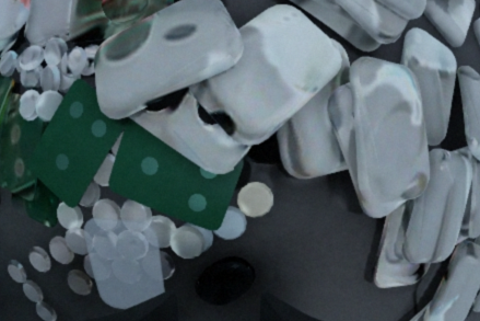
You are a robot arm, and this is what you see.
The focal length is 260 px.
> Gripper needs to face the spot at [225, 194]. What's the shift across and up/down?
a. 0.002 meters to the right / 0.040 meters down
b. 0.002 meters to the right / 0.040 meters up
b.
> What's the along-axis gap between the gripper tips and the spot at [225, 194], in meters?
0.013 meters
> Is the gripper lined up with the spot at [235, 295] to within 0.018 meters?
a. Yes
b. No
a.
> Distance of the spot at [235, 295] from the lens?
a. 0.092 meters
b. 0.172 meters
a.
